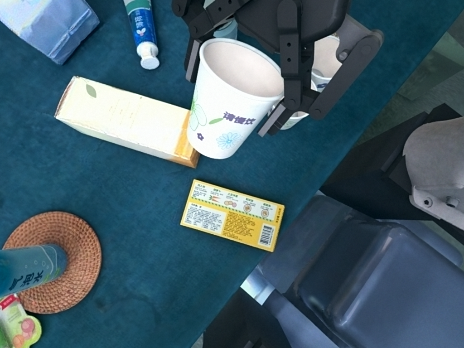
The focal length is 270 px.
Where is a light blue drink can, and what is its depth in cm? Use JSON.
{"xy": [19, 272], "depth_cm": 32.1}
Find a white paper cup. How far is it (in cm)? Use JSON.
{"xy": [219, 113], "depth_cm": 20.2}
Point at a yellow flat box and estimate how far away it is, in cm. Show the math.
Position in the image: (202, 210)
Opposite edges: (186, 202), (279, 229)
Size in pixels = sqrt((279 - 186)^2 + (229 - 202)^2) = 97 px
Real size: about 15.3 cm
Distance = focal length * real size / size in pixels = 270 * 15.3 / 97 = 42.6 cm
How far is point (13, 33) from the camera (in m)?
0.486
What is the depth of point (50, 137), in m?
0.459
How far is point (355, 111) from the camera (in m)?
0.479
